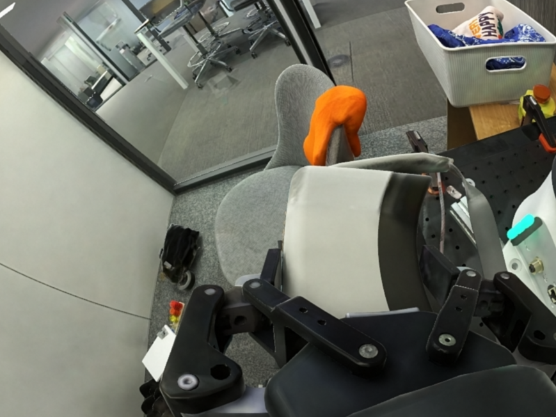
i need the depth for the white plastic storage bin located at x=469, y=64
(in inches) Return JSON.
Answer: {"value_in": 15.8}
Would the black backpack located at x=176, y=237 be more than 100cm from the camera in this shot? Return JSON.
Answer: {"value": true}
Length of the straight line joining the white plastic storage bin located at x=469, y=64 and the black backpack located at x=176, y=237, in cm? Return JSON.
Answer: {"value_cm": 157.7}
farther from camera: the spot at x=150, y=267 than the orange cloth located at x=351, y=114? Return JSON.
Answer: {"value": true}
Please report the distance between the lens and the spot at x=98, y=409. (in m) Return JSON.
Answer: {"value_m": 1.016}
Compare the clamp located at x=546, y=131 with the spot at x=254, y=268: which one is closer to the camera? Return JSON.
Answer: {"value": "clamp located at x=546, y=131"}
